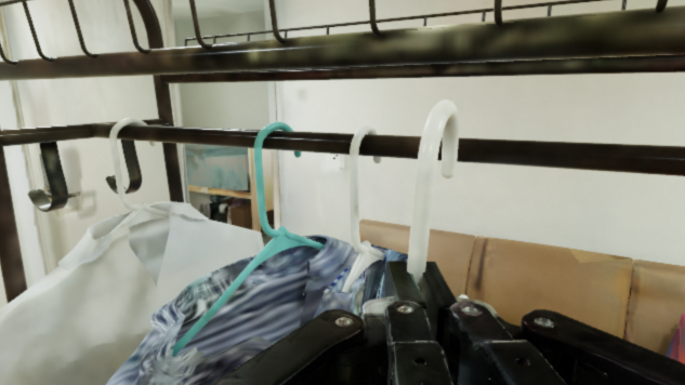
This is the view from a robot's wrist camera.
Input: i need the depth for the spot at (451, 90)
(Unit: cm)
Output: 198.9 cm
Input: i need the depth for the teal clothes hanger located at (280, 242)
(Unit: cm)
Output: 39.8 cm
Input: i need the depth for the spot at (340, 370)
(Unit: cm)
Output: 11.6 cm
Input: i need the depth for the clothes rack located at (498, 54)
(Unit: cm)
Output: 18.1 cm
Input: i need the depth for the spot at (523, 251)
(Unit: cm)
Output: 182.8 cm
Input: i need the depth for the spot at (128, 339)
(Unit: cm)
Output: 47.9 cm
